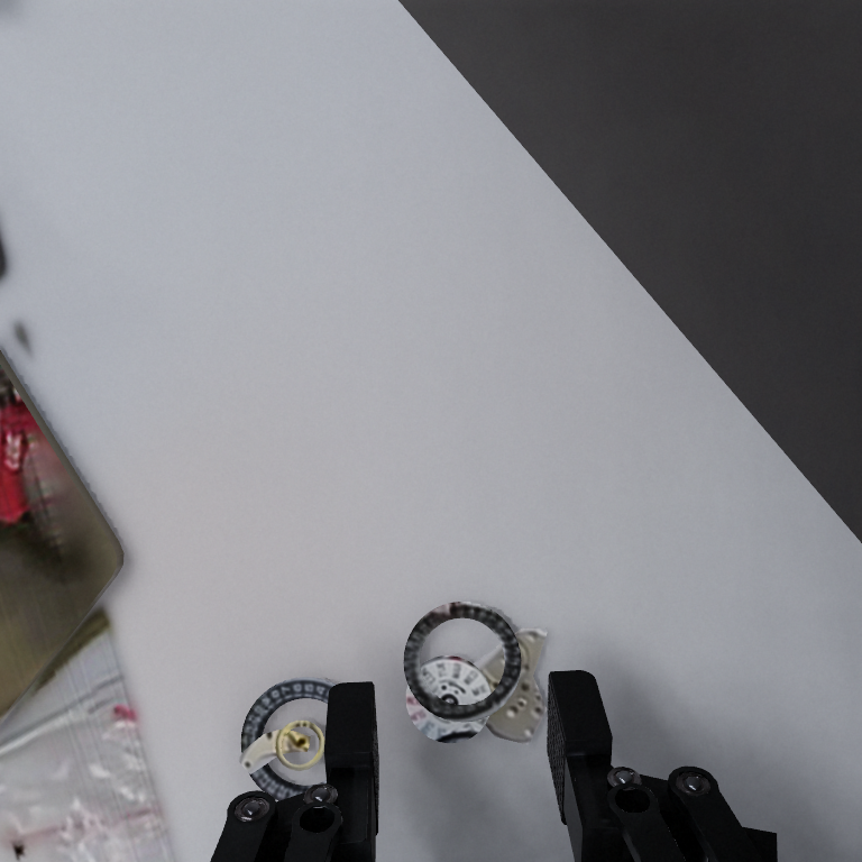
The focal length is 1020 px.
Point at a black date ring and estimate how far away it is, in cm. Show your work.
Position in the image: (457, 712)
Edges: (420, 619), (504, 704)
Size in pixels = sqrt((504 - 420)**2 + (704 - 619)**2) = 120 px
Physical size ~ 2.3 cm
Distance from the camera = focal length * physical size / size in pixels = 1020 * 2.3 / 120 = 19.6 cm
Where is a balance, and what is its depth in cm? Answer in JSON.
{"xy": [269, 749], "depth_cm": 20.2}
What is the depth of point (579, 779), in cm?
16.0
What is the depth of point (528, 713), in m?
0.205
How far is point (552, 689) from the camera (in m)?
0.176
